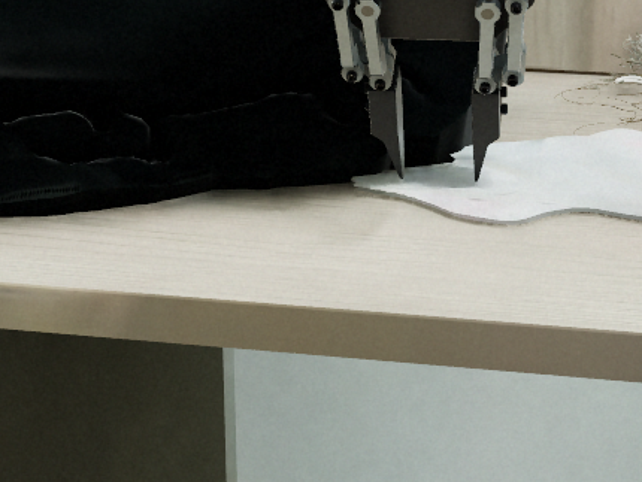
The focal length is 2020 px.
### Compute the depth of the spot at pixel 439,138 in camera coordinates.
981 millimetres

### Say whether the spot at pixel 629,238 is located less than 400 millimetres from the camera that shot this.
nope

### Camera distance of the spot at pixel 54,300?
830 millimetres

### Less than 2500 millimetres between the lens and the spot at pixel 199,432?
yep

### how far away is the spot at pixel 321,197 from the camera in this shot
955 millimetres

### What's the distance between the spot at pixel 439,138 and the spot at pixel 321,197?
70 millimetres

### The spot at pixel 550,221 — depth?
912 millimetres

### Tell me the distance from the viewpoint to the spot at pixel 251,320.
808 millimetres

